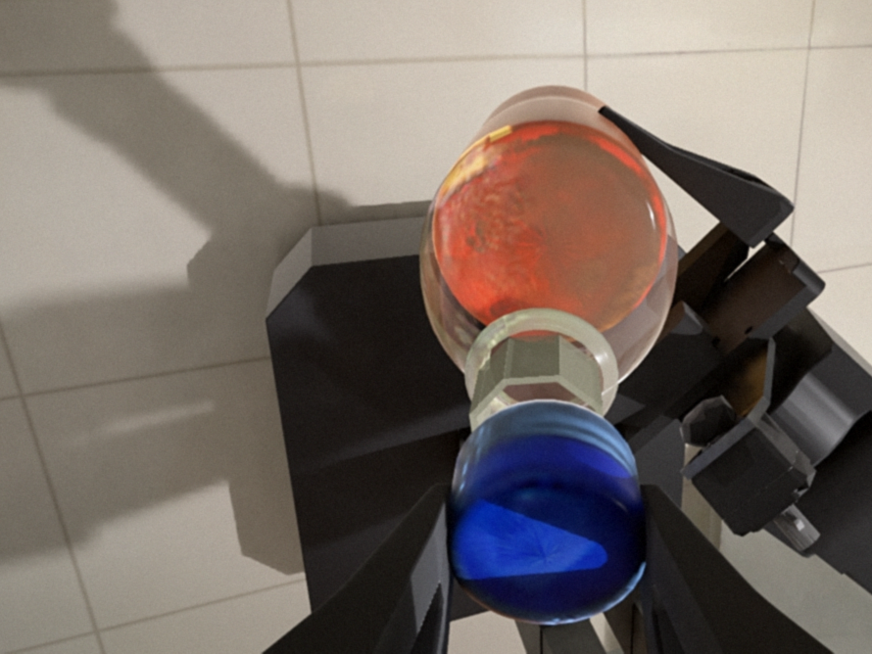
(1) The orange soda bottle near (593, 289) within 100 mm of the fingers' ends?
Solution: Yes.
